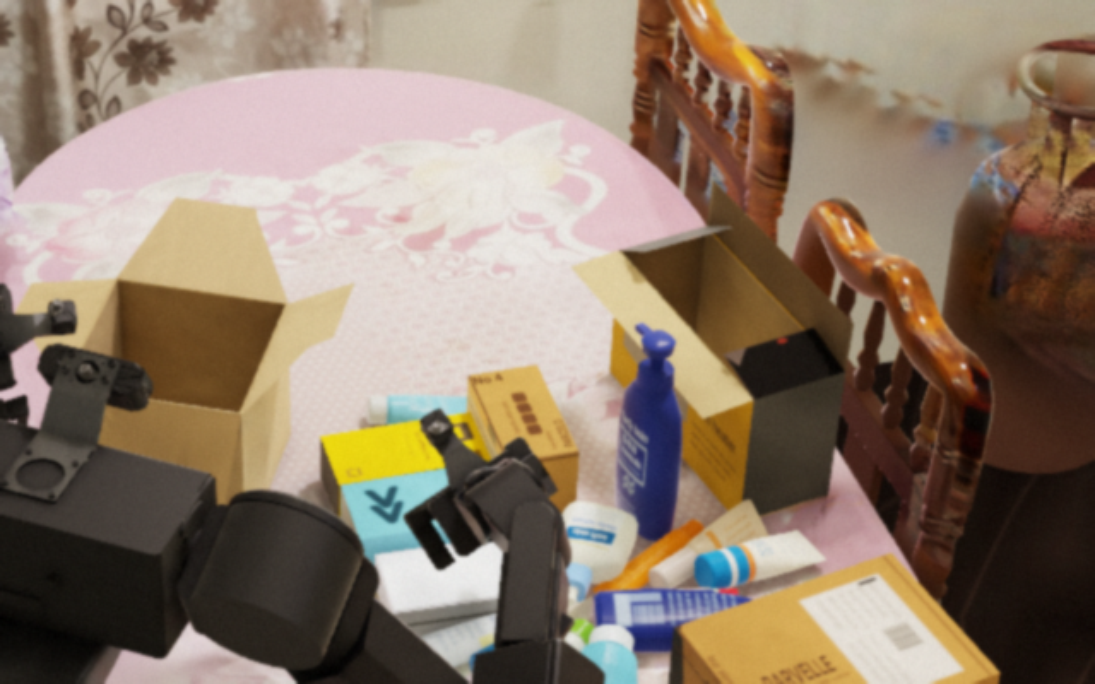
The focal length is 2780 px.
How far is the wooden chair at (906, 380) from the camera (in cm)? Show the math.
Real span ≈ 39.0 cm
Endpoints: (868, 229), (952, 562)
Span in pixels = √((952 − 868)² + (562 − 229)²) = 343 px
Depth = focal length × real span / span in pixels = 2780 × 39.0 / 343 = 316.1 cm
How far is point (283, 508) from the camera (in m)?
2.254
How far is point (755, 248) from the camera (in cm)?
310.8
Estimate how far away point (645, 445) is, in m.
2.947
